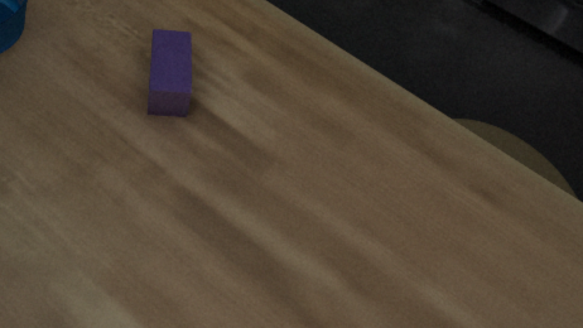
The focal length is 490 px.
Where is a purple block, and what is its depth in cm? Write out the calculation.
Position in the image: (178, 54)
Edge pixels: (168, 116), (174, 30)
Apparent size = sqrt((174 - 168)^2 + (116 - 30)^2) = 86 px
True size ≈ 8.5 cm
Distance from the camera = focal length * true size / apparent size = 490 * 8.5 / 86 = 48.4 cm
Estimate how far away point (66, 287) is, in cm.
36.0
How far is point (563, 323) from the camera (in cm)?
40.3
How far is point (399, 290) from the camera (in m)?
0.398
